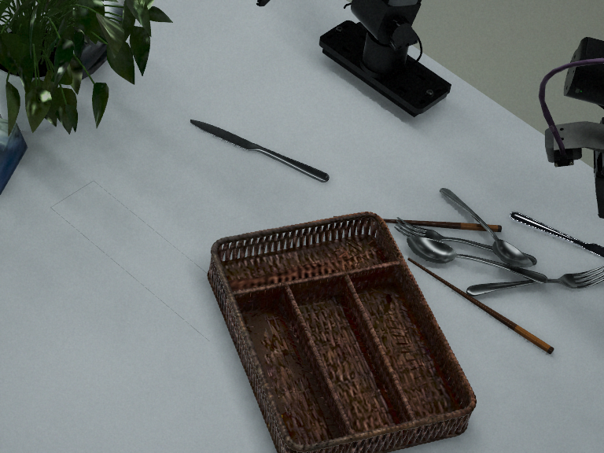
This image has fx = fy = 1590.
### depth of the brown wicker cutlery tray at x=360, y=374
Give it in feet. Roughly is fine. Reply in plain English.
6 feet, roughly.

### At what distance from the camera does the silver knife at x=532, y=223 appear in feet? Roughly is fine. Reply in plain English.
Its depth is about 7 feet.

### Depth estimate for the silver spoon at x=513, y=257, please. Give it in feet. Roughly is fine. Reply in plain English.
The camera is 7 feet from the silver spoon at x=513, y=257.

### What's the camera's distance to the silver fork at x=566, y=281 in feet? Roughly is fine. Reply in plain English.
It's about 7 feet away.

